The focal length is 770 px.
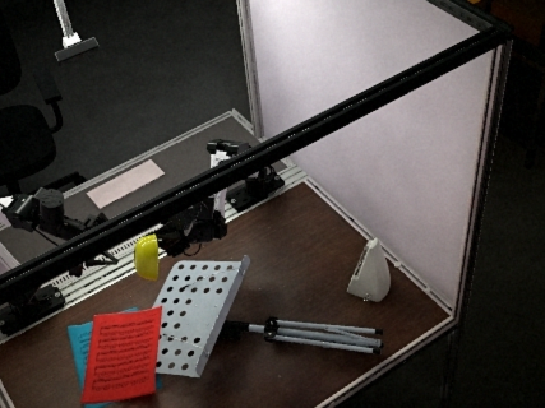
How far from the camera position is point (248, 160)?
4.214 feet

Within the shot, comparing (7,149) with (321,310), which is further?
(7,149)

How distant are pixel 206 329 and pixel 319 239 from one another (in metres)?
0.51

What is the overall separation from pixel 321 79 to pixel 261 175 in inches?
15.16

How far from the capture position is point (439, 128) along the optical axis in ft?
6.13

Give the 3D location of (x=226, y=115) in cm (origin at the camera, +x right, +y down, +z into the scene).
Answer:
(-17.3, -33.5, 291.2)

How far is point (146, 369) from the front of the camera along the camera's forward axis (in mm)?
2102

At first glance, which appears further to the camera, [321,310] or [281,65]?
[281,65]

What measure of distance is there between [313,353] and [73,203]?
102.3 centimetres

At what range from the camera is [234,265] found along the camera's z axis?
2.28m

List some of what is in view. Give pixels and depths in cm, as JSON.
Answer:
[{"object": "music stand", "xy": [204, 318], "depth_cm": 216.7}, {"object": "blue music sheet", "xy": [79, 351], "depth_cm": 219.5}, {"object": "pale flat rectangle", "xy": [118, 185], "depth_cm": 266.7}, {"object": "white metronome", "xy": [375, 291], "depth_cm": 221.4}, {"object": "yellow green bowl", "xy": [147, 258], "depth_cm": 185.3}, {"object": "red music sheet", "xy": [124, 351], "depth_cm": 217.6}]

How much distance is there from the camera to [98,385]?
2.11m

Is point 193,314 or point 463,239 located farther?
point 193,314

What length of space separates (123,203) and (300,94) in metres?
0.71

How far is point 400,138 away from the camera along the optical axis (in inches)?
80.30

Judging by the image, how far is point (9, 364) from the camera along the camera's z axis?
7.168ft

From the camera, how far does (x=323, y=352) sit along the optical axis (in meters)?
2.13

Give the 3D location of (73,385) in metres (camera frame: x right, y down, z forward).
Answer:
(-0.547, 0.499, 2.119)
